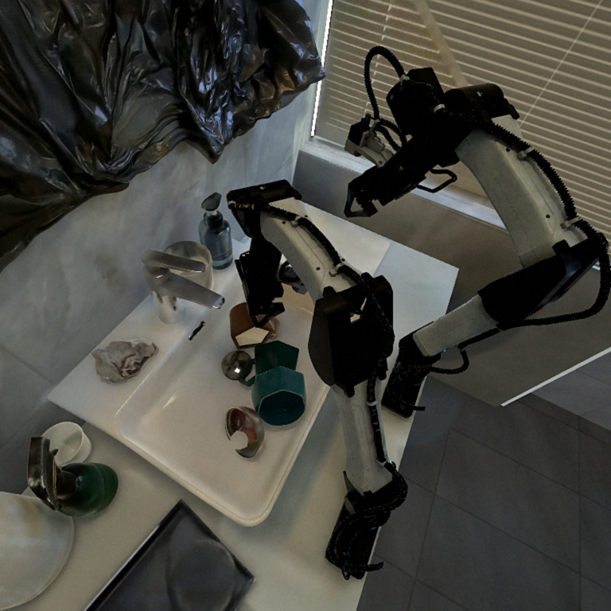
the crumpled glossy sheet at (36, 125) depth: 35 centimeters.
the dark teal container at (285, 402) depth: 67 centimeters.
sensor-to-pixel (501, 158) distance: 40 centimeters.
